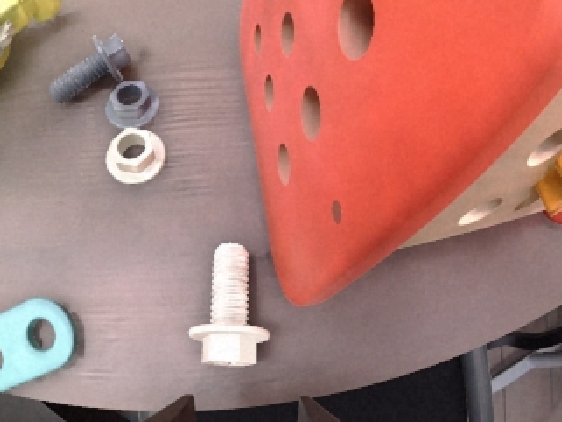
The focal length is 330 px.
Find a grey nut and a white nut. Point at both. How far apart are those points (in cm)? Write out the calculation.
Grey nut: pixel (147, 97), depth ≈ 16.8 cm
White nut: pixel (151, 160), depth ≈ 16.1 cm
Offset in the image plane ≈ 3.6 cm
Depth offset = 16.8 - 16.1 = 0.7 cm
Distance = sqrt(offset in the image plane^2 + depth offset^2) = sqrt(3.6^2 + 0.7^2) = 3.7 cm
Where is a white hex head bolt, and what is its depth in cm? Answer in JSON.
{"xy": [235, 330], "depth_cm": 11.0}
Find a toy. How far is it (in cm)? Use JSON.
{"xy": [421, 16], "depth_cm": 4.2}
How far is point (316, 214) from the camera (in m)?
0.095
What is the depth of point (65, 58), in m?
0.188
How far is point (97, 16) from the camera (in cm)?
20.9
